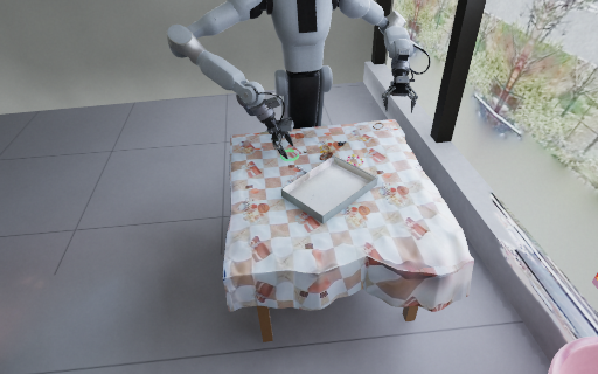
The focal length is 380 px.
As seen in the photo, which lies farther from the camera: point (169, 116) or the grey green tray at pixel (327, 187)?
point (169, 116)

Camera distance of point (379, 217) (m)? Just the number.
1.31

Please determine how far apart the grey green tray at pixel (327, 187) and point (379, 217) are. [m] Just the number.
0.24

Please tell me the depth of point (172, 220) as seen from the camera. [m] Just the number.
2.10

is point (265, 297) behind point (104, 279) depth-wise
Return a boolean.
false

